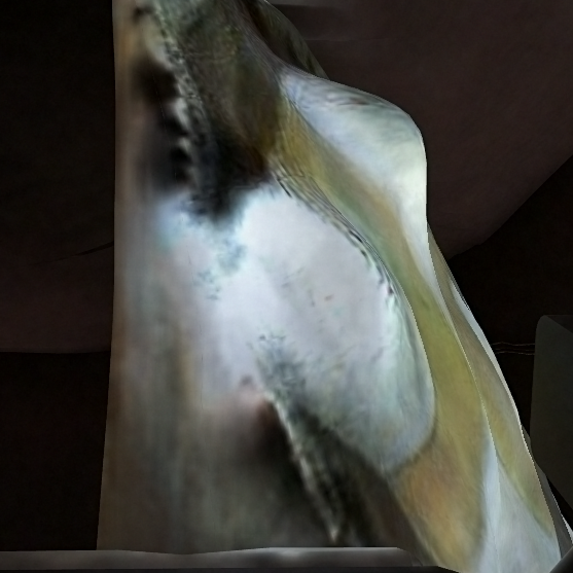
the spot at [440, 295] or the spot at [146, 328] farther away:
The spot at [440, 295]
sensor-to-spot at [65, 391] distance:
386 mm
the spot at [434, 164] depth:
332 mm
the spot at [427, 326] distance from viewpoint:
136 mm
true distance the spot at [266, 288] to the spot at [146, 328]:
19 mm
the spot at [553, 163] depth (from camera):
405 mm
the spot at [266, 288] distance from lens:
112 mm
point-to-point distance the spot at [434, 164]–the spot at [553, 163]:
110 mm
